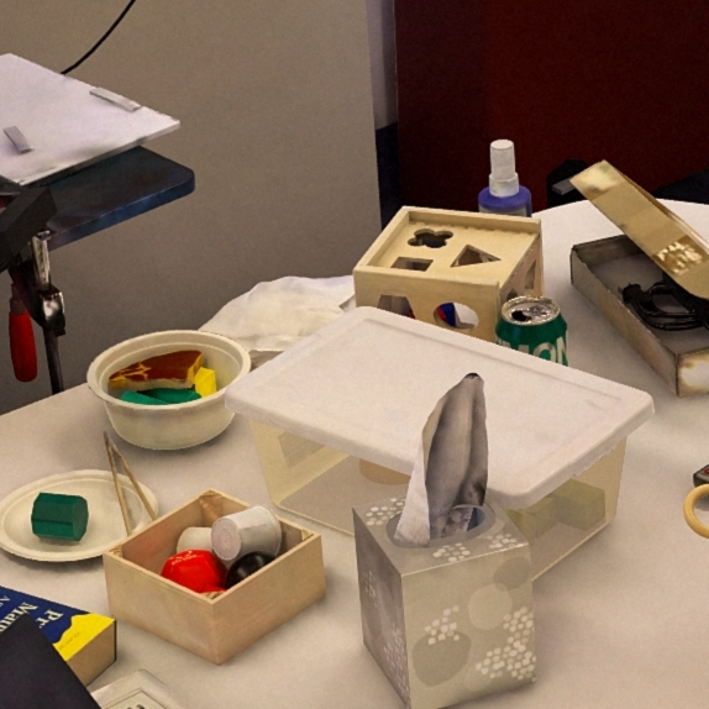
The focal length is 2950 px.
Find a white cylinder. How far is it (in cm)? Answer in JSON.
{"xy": [235, 537], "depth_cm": 247.8}
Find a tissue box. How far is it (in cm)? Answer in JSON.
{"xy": [445, 600], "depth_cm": 230.0}
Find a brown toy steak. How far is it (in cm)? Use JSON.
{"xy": [152, 373], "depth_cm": 278.8}
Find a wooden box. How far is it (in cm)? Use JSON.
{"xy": [274, 602], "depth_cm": 245.3}
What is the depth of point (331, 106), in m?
4.351
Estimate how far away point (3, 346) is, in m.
4.126
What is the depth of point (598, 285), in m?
2.889
